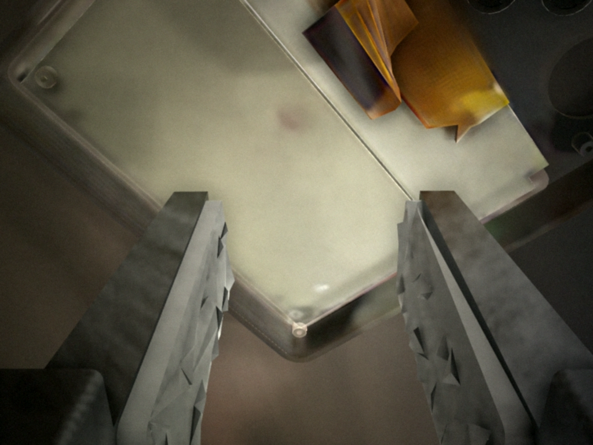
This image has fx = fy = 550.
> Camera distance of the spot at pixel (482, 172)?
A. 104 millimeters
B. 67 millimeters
A
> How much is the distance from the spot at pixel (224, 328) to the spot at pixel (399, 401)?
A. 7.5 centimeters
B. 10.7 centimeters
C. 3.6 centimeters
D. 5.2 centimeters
D
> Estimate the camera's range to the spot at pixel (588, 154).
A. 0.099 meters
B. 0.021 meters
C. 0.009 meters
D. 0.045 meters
A
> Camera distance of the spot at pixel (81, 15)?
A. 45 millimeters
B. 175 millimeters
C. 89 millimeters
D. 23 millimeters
C
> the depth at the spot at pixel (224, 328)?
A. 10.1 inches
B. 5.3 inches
B
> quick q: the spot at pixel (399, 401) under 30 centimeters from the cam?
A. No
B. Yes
B
